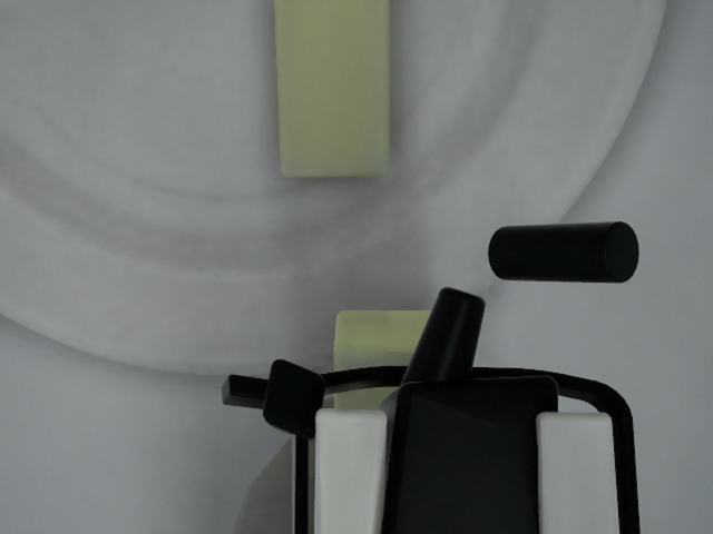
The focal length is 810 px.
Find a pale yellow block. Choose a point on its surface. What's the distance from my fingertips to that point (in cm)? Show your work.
Where the fingertips would meet: at (359, 409), depth ≈ 13.5 cm
Pale yellow block: at (342, 121), depth ≈ 14.8 cm
Ahead = object depth − fingertip depth = 14.8 − 13.5 = 1.3 cm
Right of the fingertips ≈ -0.3 cm
Down from the fingertips ≈ -5.0 cm
Total distance = √(ahead² + right² + down²) = √(1.3² + (-0.3)² + (-5.0)²) = 5.2 cm
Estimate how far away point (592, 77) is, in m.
0.154
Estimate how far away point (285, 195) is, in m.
0.172
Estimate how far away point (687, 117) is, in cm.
16.9
